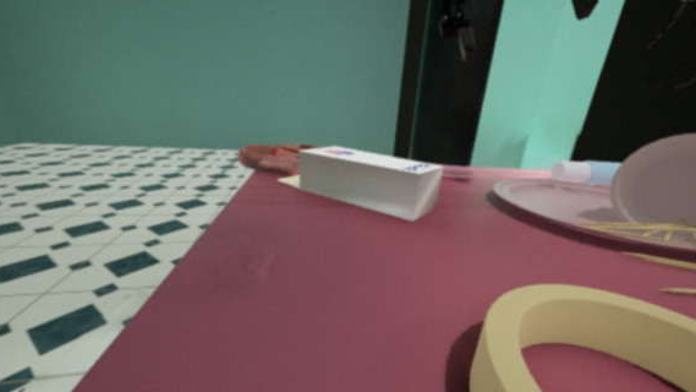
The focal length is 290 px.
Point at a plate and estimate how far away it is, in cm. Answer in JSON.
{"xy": [559, 195], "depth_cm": 26.7}
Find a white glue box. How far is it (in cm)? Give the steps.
Pixel: (348, 168)
Opposite edges: (299, 169), (437, 195)
Size in pixels = sqrt((437 - 299)^2 + (195 - 169)^2) = 140 px
Physical size: about 10.8 cm
Depth = focal length * physical size / size in pixels = 290 * 10.8 / 140 = 22.4 cm
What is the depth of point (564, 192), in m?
0.28
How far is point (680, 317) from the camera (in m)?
0.08
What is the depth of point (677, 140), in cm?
17.2
